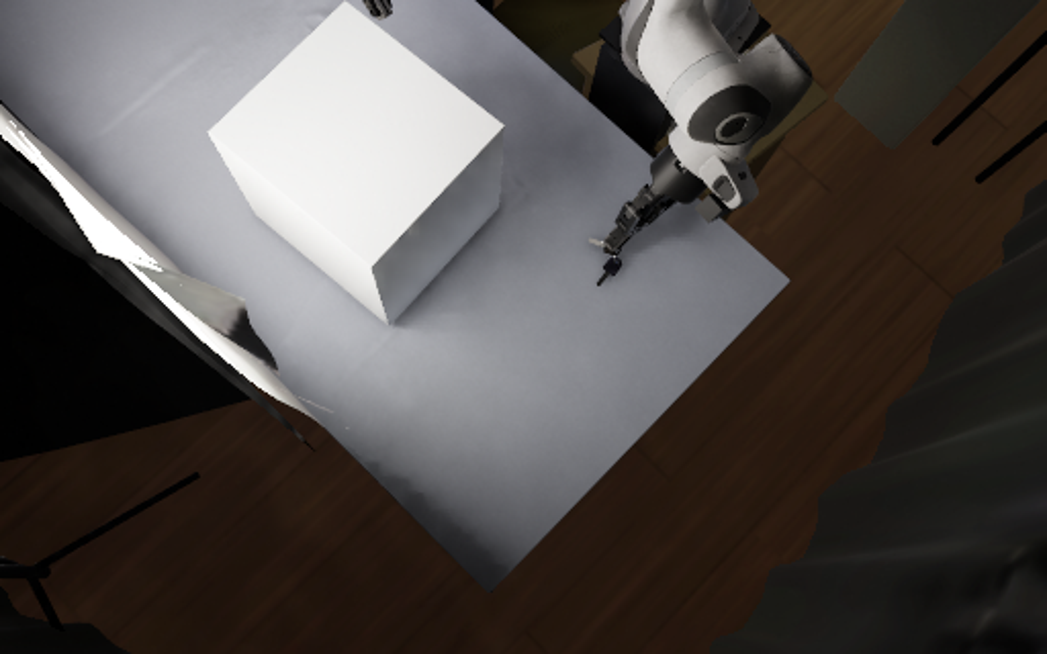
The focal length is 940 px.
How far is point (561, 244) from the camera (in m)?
1.324
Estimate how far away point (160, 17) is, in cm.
138.3
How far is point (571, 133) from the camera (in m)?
1.370
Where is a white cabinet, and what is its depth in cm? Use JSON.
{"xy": [338, 144], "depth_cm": 107.5}
